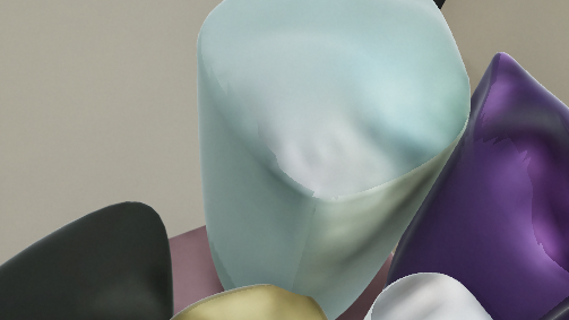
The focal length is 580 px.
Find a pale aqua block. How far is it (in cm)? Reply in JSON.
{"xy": [287, 112], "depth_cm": 12.4}
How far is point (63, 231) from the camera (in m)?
0.16
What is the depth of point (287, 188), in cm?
12.5
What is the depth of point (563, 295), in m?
0.13
